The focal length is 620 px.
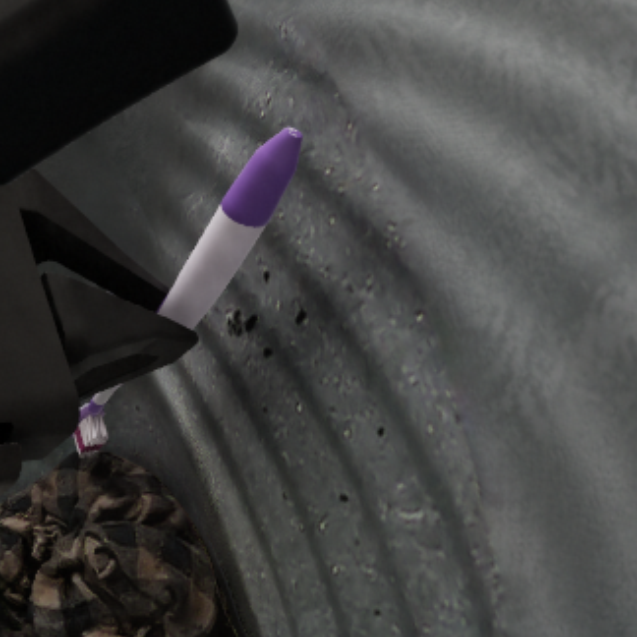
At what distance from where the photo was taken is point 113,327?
134 millimetres

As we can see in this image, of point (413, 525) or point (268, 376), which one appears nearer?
point (413, 525)

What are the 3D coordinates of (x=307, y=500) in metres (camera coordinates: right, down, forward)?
(-0.002, 0.053, 0.177)

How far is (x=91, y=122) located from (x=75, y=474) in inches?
9.05

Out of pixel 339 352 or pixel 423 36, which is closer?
pixel 423 36

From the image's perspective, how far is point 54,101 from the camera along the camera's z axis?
0.068 metres

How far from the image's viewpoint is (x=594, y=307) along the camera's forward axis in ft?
0.384

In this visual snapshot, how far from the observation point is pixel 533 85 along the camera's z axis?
4.88 inches

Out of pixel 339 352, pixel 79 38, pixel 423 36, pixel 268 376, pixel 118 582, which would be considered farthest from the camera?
pixel 118 582

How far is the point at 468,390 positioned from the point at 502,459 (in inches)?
0.68

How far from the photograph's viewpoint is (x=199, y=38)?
0.234 ft

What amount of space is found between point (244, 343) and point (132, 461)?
117 mm

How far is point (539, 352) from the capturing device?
12.7 cm

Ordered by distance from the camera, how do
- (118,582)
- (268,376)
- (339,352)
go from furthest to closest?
1. (118,582)
2. (268,376)
3. (339,352)

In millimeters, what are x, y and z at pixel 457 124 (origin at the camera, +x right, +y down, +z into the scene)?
(34, -45, 140)

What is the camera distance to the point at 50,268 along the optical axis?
23.8cm

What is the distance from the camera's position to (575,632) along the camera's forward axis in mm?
116

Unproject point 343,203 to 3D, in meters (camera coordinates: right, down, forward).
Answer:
(0.007, -0.030, 0.164)

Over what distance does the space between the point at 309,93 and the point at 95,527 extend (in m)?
0.198

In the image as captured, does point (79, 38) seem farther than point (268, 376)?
No

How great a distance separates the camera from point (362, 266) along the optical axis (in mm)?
163

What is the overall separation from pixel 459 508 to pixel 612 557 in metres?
0.039

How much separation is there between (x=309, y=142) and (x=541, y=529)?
0.118 metres
